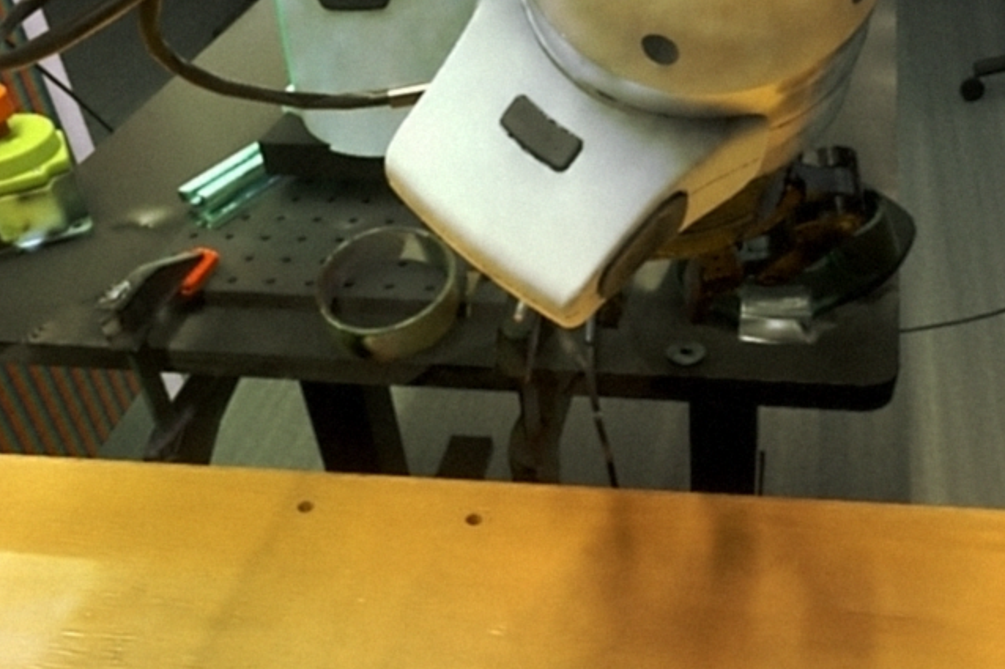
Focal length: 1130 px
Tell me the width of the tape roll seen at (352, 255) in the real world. approximately 7.9 centimetres
